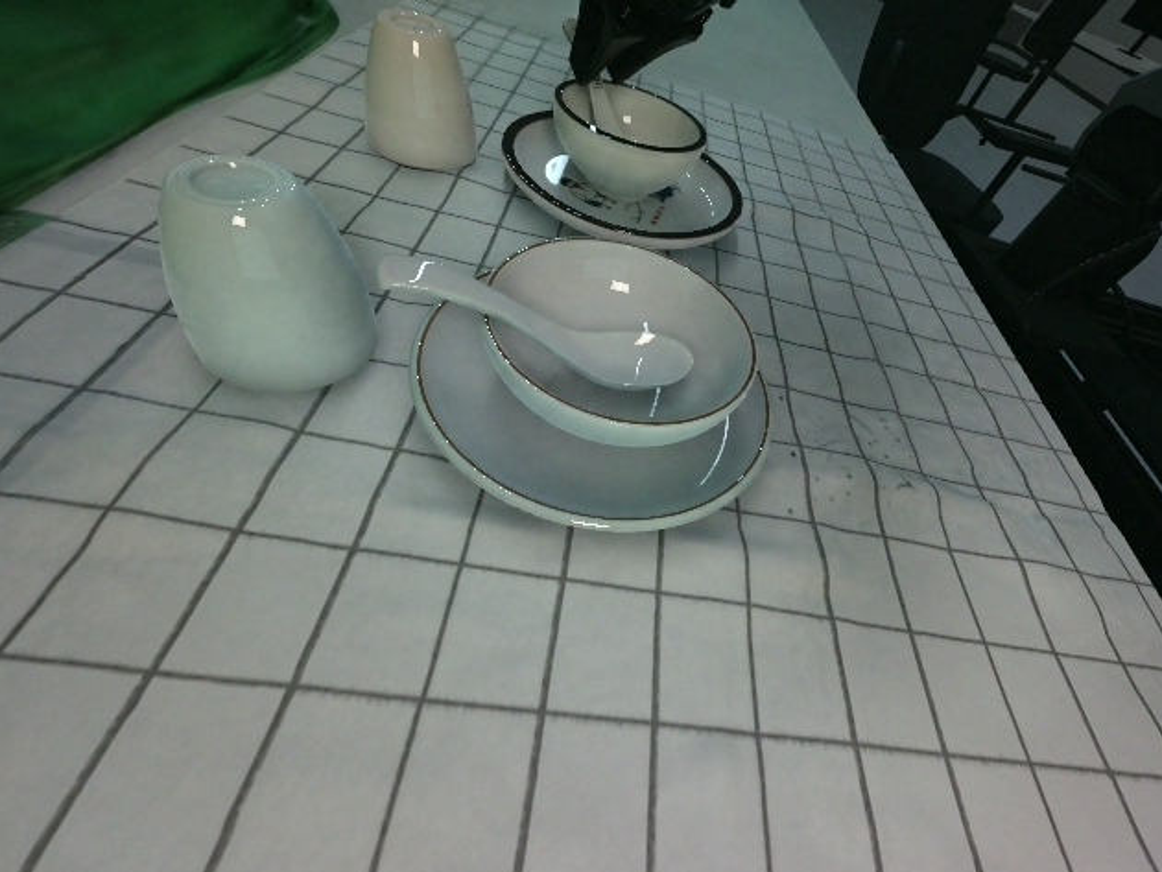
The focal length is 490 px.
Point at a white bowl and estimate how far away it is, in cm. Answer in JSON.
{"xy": [628, 163], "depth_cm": 32.2}
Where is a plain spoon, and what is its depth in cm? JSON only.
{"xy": [650, 371], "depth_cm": 24.9}
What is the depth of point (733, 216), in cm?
36.6
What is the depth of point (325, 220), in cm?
19.4
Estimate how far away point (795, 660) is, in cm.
19.7
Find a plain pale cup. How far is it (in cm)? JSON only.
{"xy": [244, 257], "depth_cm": 17.2}
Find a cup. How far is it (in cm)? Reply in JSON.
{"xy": [432, 100], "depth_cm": 31.7}
